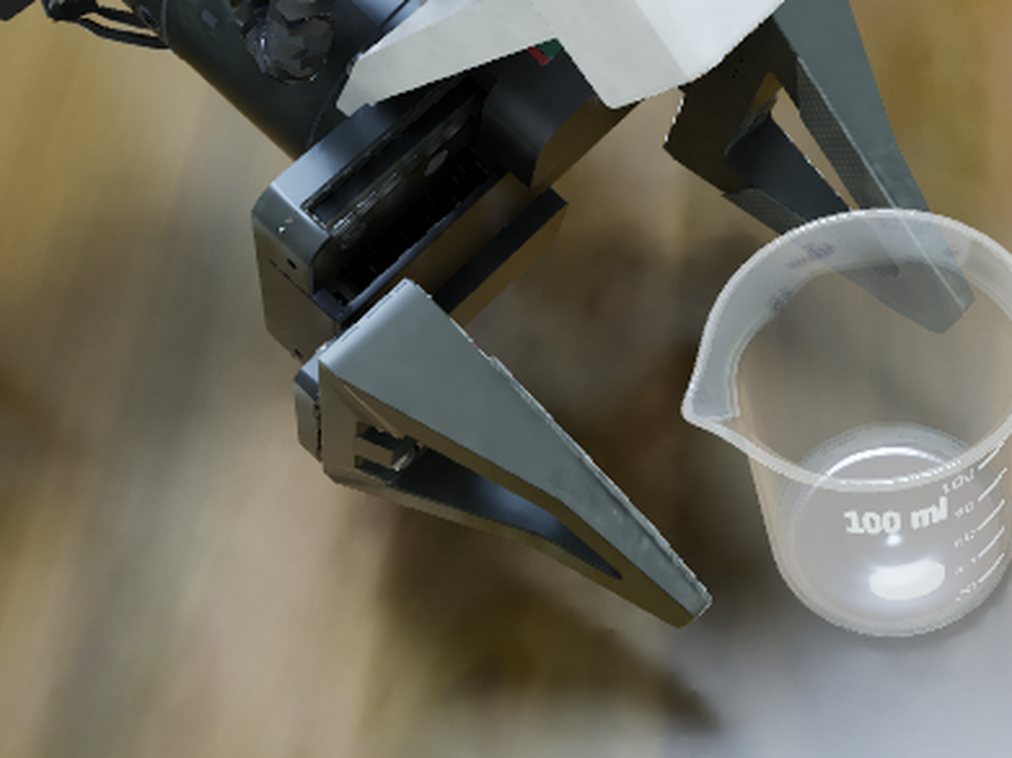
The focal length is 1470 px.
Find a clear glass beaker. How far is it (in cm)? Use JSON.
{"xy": [909, 508], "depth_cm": 25.3}
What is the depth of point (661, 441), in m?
0.336
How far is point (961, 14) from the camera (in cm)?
38.9
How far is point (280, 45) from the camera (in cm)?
22.6
